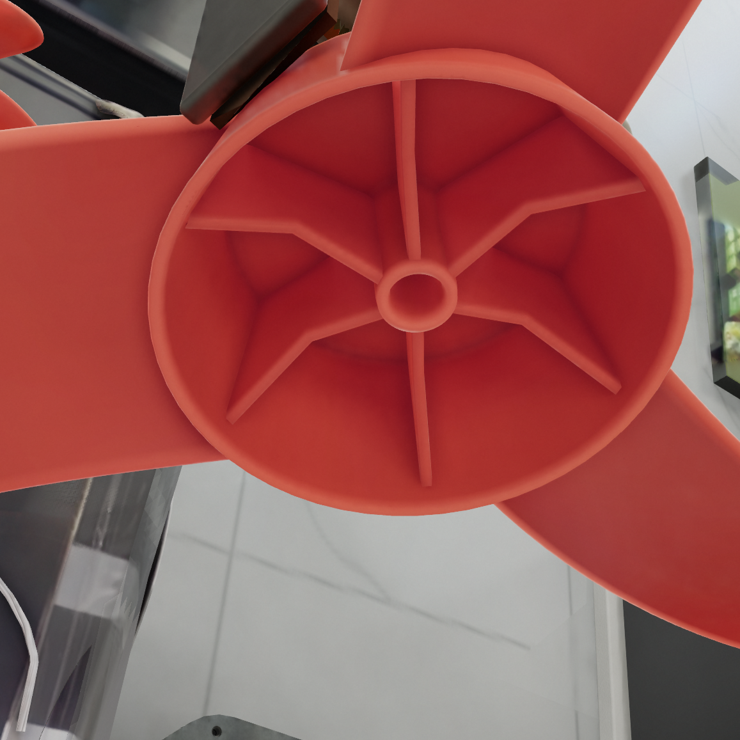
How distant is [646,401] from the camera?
0.144 m

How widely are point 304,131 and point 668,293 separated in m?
0.062

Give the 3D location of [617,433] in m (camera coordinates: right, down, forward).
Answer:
(0.039, 0.010, 0.148)

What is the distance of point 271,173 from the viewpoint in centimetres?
14.8

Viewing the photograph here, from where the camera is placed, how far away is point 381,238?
0.482 ft

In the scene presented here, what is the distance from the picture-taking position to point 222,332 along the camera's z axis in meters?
0.155

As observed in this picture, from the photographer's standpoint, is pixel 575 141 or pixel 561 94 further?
pixel 575 141

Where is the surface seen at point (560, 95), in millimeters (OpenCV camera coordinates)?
(23, -33, 114)

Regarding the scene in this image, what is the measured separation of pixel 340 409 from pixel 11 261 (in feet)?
0.197

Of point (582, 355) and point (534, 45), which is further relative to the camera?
point (582, 355)

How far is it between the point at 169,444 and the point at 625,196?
8.1 cm

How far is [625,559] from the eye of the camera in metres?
0.208

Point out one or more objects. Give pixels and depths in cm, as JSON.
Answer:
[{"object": "thin white strand", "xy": [22, 724], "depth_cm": 53.1}]

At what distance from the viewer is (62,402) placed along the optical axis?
0.156 metres

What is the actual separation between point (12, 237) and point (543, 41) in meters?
0.087

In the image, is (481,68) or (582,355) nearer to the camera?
(481,68)

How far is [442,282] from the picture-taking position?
139mm

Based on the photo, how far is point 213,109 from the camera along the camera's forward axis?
0.137m
